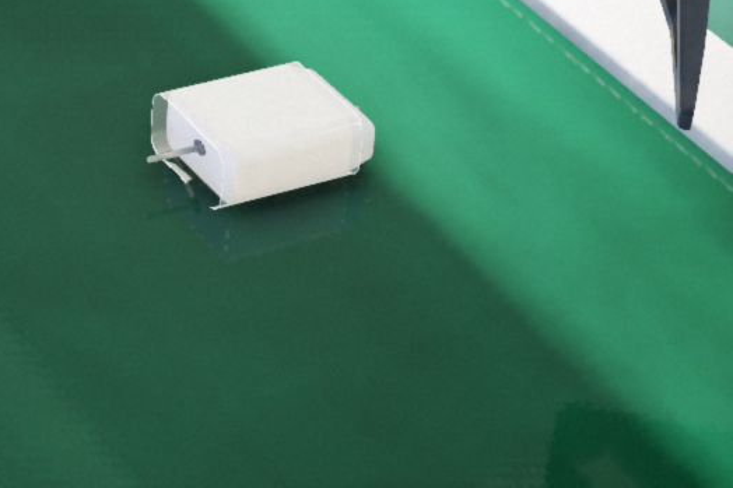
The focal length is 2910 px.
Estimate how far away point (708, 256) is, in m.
0.82
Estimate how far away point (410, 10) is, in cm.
93.5
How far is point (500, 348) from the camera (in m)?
0.78
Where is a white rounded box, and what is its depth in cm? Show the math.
Position in the image: (291, 120)
Edges: (148, 161), (359, 108)
Span in pixels = √((359 − 148)² + (161 − 108)²) = 218 px
Real span ≈ 6.5 cm
Depth = focal length × real span / span in pixels = 2910 × 6.5 / 218 = 86.8 cm
